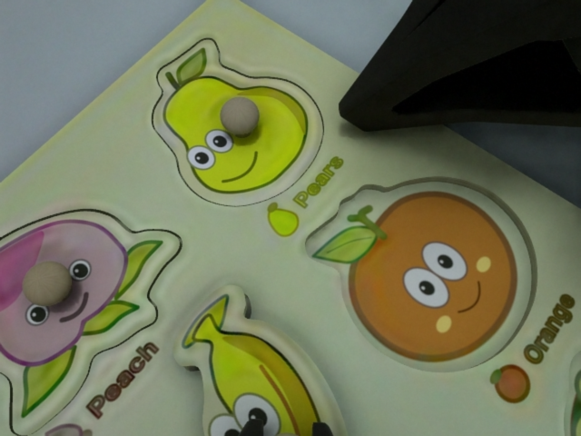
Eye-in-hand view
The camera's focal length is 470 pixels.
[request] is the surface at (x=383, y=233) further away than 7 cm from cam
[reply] yes
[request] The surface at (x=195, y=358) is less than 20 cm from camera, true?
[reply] yes
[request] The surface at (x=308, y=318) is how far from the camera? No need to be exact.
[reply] Looks like 13 cm.
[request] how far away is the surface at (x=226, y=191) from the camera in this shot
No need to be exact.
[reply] Close to 14 cm.
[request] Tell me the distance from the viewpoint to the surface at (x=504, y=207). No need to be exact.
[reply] The camera is 14 cm from the surface at (x=504, y=207).
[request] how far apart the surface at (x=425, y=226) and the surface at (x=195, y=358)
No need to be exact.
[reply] Estimated: 8 cm.
